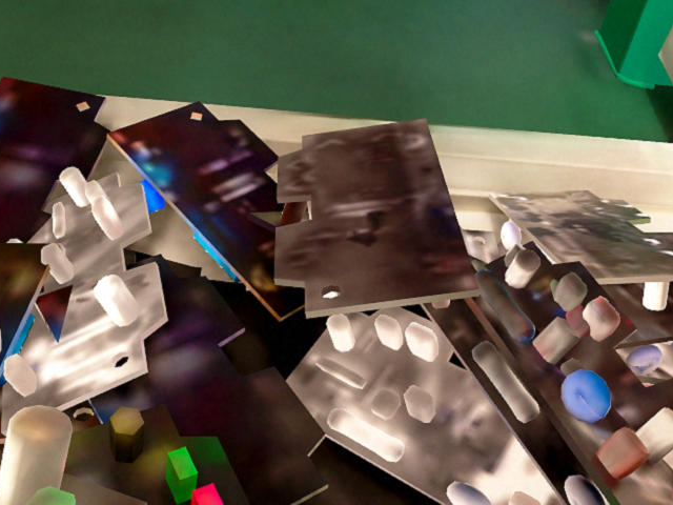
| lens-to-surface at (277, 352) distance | 8.9 inches. |
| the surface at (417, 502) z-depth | 7.8 inches. |
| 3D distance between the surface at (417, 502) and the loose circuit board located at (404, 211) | 2.7 inches. |
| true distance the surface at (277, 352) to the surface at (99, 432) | 3.1 inches. |
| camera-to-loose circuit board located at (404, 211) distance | 7.3 inches. |
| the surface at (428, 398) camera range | 7.5 inches. |
